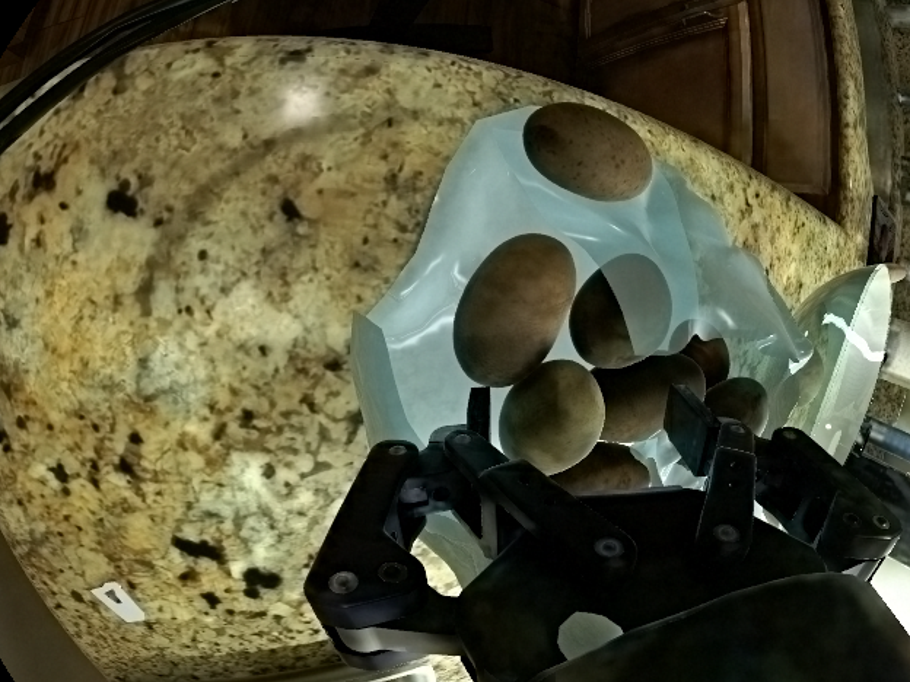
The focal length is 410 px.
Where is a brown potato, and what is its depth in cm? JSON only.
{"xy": [554, 423], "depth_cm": 16.3}
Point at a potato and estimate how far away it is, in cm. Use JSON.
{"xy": [597, 172], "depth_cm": 16.3}
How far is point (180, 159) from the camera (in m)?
0.11
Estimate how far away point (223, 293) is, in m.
0.14
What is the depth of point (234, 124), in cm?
11.7
